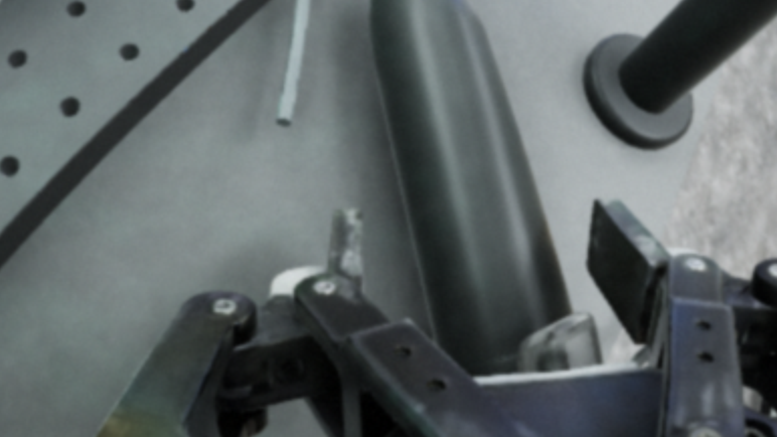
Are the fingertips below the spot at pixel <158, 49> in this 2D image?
Yes.
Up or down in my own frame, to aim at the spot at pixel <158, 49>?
I'd say up.
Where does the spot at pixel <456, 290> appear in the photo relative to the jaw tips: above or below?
The spot at pixel <456, 290> appears below the jaw tips in the photo.
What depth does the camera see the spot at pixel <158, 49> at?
I'd say 19.0 centimeters.
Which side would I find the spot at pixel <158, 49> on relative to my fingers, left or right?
Left.
